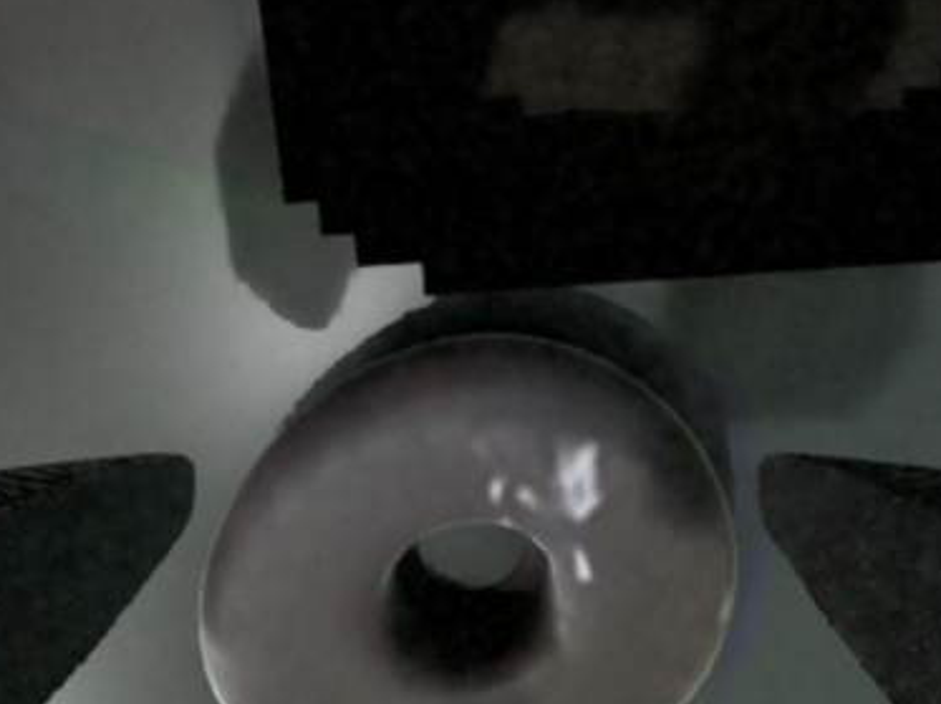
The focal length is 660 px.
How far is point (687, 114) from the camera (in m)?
0.241
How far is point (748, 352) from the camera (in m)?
0.157
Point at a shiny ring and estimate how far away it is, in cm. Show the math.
Pixel: (412, 430)
Opposite edges: (204, 569), (736, 569)
Span in pixels = 736 - 204 = 532 px
Real span ≈ 11.2 cm
Depth = focal length × real span / span in pixels = 660 × 11.2 / 532 = 13.9 cm
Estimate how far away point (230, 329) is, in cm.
15.1
